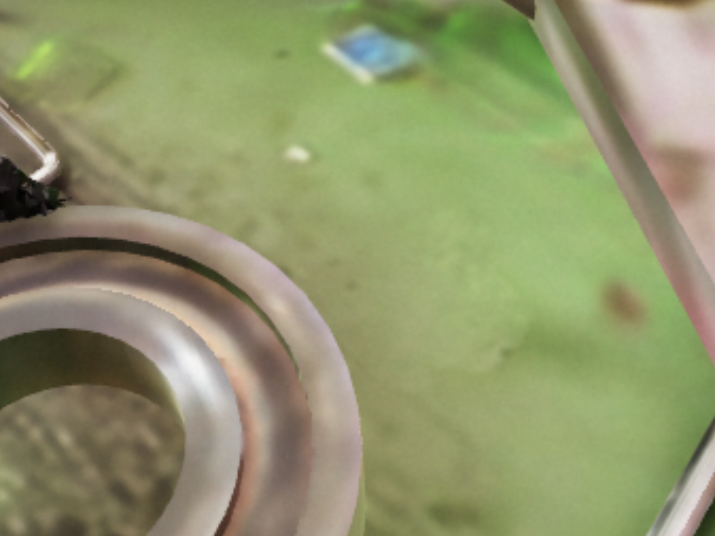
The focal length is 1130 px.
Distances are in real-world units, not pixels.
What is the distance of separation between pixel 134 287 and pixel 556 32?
7.3 cm

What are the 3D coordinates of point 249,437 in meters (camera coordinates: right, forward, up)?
(-0.013, 0.140, -0.021)

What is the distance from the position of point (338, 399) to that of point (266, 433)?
0.010m

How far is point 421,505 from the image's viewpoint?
208mm

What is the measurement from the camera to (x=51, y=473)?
0.224m

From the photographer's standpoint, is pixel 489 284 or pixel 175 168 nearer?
pixel 489 284

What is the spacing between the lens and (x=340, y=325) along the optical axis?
23.4 centimetres

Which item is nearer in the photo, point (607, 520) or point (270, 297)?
point (270, 297)

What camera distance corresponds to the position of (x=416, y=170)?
0.837 feet

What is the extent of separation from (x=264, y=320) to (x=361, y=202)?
10.5cm

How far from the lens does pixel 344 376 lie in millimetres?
141

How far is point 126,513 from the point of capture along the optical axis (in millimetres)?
216

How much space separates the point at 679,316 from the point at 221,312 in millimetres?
109

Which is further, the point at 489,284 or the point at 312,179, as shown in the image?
the point at 312,179

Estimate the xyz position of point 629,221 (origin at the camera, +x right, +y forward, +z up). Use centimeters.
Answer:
(5.7, 23.9, 1.0)

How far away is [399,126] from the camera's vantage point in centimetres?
26.4

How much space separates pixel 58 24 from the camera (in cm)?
30.2
